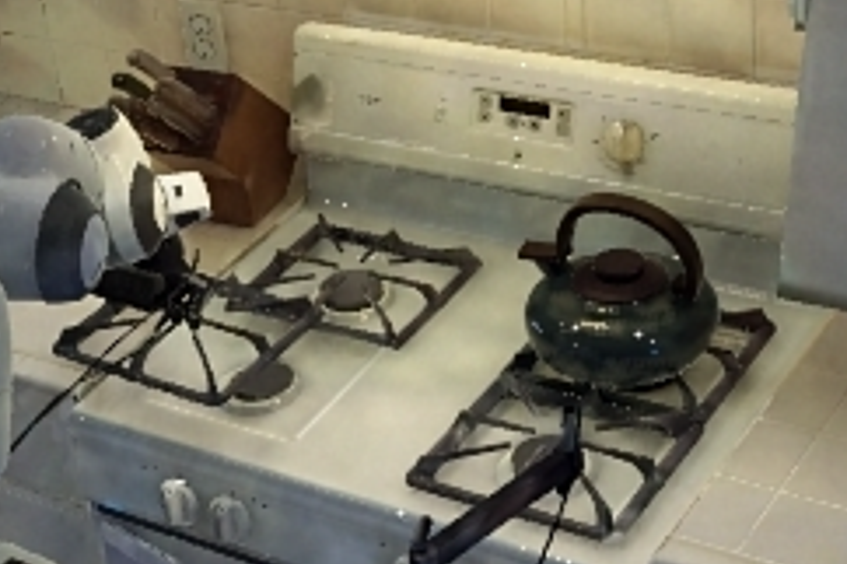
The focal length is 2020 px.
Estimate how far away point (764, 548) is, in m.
2.065
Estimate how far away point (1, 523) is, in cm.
280.1
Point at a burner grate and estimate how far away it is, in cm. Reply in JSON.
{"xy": [232, 289], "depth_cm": 255.2}
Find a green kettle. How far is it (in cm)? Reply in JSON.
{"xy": [635, 348], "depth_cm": 225.3}
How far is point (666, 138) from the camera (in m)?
2.401
